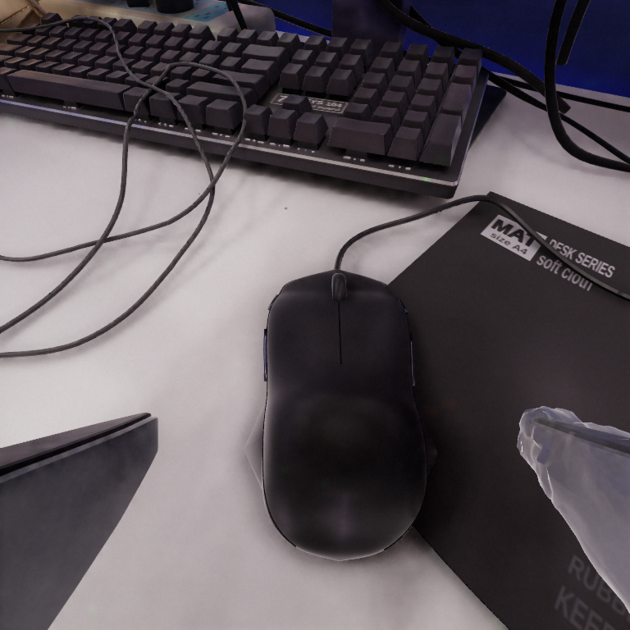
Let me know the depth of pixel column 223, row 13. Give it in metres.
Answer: ~0.339 m.
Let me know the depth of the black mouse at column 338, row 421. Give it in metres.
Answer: ~0.097 m.
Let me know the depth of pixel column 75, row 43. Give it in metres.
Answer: ~0.292 m.
